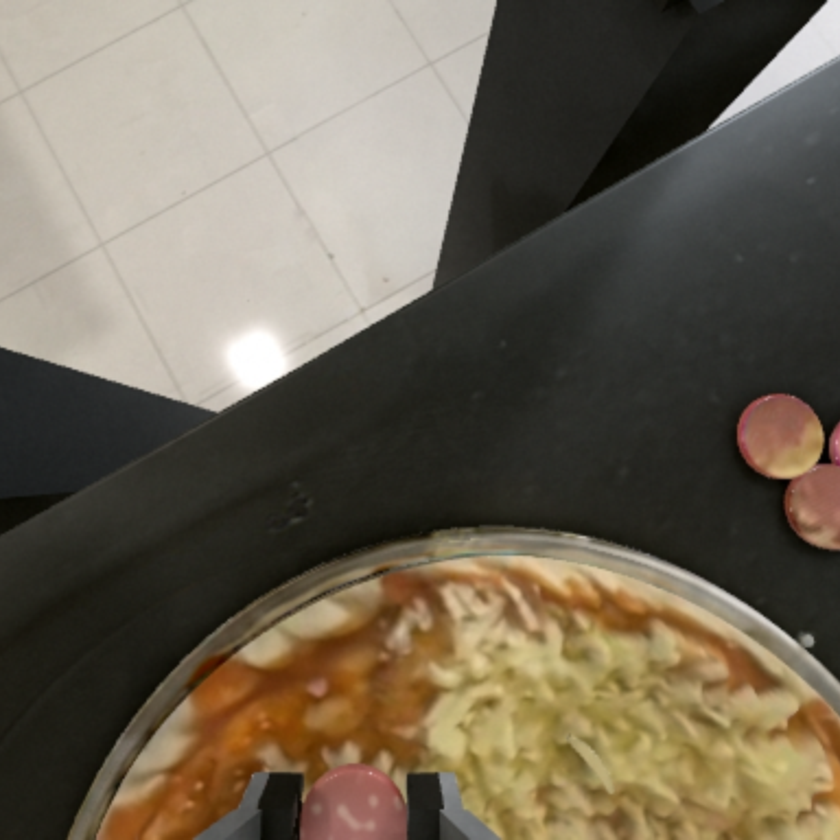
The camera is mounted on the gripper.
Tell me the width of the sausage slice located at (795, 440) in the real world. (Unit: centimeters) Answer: 3 centimeters
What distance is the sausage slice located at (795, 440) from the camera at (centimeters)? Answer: 19 centimeters
